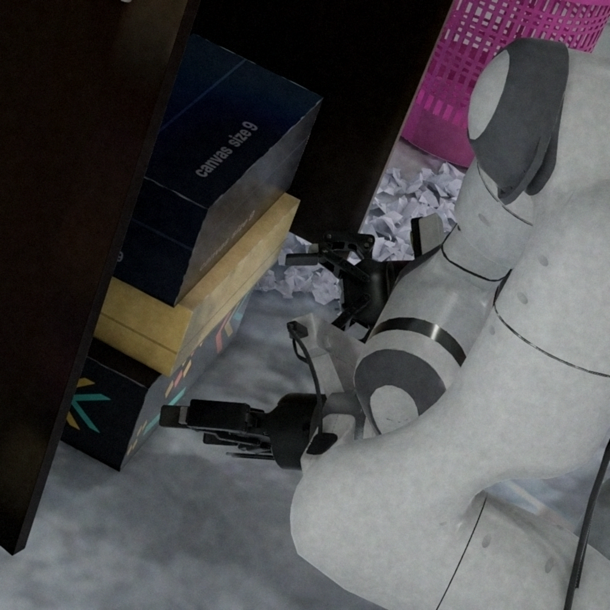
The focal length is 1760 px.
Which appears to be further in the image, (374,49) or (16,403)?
(374,49)

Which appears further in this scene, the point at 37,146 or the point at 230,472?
the point at 230,472

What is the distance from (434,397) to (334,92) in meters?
0.599

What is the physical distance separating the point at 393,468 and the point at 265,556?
0.546 meters

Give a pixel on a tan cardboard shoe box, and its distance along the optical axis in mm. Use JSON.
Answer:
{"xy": [147, 329], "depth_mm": 1742}

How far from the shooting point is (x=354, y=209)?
2091 millimetres

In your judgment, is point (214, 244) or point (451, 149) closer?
point (214, 244)

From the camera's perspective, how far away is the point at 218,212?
168.8 cm

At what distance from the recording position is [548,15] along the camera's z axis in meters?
2.408

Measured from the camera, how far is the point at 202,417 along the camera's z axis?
1662mm

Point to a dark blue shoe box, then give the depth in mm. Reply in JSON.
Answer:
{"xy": [191, 232], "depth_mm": 1658}

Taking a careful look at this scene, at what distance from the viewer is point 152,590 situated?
5.506ft

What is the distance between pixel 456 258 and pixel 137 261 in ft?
1.042

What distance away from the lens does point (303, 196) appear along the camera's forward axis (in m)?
2.110

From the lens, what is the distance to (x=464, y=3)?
7.959 feet

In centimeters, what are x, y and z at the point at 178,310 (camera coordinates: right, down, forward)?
(-12.4, 0.5, 171.8)

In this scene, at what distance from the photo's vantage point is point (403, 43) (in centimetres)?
197.4

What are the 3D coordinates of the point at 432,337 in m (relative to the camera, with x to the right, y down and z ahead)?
(0.112, 0.029, 1.553)

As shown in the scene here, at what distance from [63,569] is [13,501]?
15.3 centimetres

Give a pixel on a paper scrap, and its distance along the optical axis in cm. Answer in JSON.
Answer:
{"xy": [435, 179], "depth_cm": 248.1}
